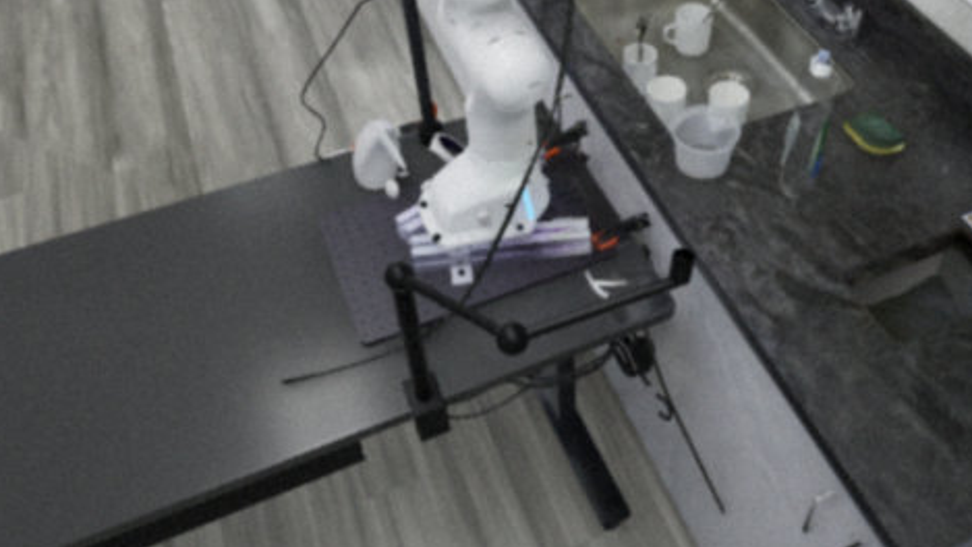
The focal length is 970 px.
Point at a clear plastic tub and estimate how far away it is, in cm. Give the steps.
Position in the image: (709, 144)
Opposite edges: (676, 141), (737, 141)
Size in the image = 737 - 676 = 61 px
Actual size ≈ 10.8 cm
Distance = focal length * actual size / size in the image = 970 * 10.8 / 61 = 171.7 cm
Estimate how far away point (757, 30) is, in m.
2.113
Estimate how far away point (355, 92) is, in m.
3.119
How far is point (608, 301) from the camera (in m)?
1.080
